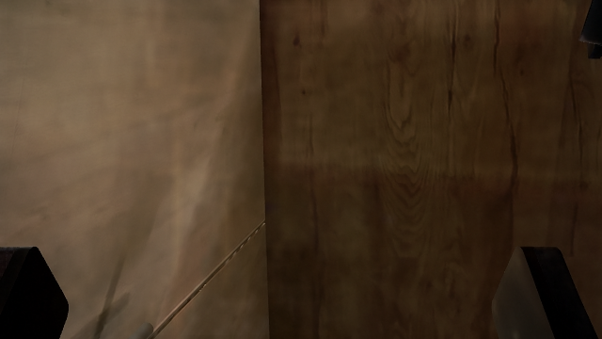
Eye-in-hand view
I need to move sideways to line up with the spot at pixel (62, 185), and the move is 17.7 cm left.
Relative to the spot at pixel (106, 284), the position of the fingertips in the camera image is higher.
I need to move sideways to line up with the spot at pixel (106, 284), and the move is 16.6 cm left.
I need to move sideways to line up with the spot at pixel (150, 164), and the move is 14.4 cm left.
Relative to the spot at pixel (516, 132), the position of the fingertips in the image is lower.
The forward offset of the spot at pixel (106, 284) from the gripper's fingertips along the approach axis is 19.1 cm.
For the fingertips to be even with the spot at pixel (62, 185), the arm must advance 20.8 cm.
